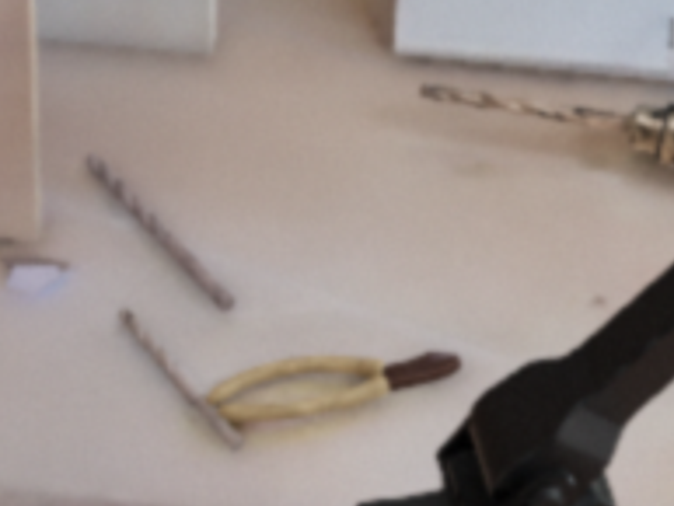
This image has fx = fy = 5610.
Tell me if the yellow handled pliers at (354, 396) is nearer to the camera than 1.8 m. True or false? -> false
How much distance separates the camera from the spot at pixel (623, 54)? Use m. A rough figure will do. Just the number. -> 3.7
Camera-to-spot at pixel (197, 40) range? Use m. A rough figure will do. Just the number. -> 3.7
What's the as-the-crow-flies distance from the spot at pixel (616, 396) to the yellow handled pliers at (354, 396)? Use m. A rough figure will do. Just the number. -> 0.4
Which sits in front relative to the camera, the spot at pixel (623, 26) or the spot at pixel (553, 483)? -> spot at pixel (553, 483)
